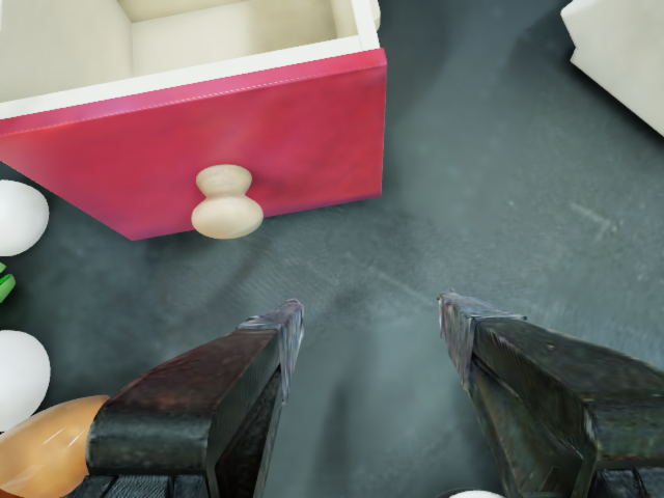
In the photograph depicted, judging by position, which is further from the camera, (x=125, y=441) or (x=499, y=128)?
(x=499, y=128)

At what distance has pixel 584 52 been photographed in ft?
0.699

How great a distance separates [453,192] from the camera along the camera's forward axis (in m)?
0.217

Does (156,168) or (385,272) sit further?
(385,272)

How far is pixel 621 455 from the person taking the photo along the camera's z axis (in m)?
0.071

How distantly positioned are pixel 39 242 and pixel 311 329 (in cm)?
14.1

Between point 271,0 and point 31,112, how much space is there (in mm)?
150

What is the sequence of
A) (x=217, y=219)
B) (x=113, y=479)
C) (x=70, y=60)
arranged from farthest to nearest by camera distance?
(x=70, y=60) > (x=217, y=219) > (x=113, y=479)

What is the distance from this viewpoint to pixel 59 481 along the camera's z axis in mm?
171

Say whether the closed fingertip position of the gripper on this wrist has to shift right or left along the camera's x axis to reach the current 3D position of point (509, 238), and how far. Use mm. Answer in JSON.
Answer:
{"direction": "right", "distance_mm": 67}

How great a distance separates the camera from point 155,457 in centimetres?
7.3

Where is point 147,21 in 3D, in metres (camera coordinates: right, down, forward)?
(-0.095, -0.117, 0.241)

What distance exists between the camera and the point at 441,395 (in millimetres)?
192

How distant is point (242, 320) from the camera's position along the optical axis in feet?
0.683

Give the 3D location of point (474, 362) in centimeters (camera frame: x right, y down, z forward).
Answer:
(3.9, 3.1, 12.6)

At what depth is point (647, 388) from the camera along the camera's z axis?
0.076 m

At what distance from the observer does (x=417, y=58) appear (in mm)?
239

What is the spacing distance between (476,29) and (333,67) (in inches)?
6.07

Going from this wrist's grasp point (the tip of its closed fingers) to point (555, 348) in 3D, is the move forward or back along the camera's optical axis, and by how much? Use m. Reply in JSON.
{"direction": "back", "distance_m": 0.057}

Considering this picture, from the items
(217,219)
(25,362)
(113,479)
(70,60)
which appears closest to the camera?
(113,479)

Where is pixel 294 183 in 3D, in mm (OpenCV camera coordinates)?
(-15, -25, 180)

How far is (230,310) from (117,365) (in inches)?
2.17

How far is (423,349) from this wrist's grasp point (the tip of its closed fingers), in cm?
5.8

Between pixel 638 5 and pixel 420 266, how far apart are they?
5.16 inches

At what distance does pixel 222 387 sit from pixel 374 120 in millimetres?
96

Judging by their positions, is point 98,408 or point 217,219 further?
point 98,408

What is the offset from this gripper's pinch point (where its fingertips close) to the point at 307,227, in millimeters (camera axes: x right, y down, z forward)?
(-23, -28, 65)
